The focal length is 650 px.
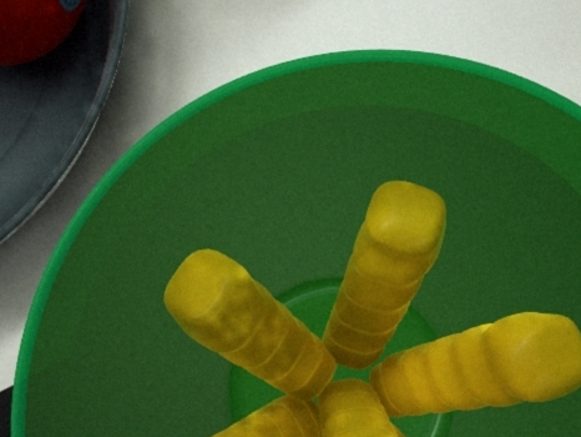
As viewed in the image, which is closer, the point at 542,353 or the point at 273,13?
the point at 542,353

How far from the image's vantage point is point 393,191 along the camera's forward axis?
3.88 inches

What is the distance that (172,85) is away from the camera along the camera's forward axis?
0.28m

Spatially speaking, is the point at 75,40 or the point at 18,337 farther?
the point at 75,40

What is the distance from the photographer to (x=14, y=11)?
0.23 meters

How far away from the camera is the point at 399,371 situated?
0.13 m

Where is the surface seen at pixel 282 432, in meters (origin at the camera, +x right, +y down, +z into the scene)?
(-0.001, 0.038, 0.114)

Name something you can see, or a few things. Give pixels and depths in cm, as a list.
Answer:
- toy chip (546, 362): 9.0 cm

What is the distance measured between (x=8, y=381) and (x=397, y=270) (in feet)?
0.65

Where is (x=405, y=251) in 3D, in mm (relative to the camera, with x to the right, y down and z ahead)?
(17, 5, 96)

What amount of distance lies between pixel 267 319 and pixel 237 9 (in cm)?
21.0

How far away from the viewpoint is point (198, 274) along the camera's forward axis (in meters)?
0.10

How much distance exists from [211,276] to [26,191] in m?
0.19

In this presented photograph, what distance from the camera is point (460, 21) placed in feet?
0.92

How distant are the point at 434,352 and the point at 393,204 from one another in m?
0.03

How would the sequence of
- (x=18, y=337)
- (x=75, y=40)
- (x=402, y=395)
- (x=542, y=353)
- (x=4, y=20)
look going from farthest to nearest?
(x=75, y=40)
(x=18, y=337)
(x=4, y=20)
(x=402, y=395)
(x=542, y=353)

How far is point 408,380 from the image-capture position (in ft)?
0.40

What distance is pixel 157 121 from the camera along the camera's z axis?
0.27 metres
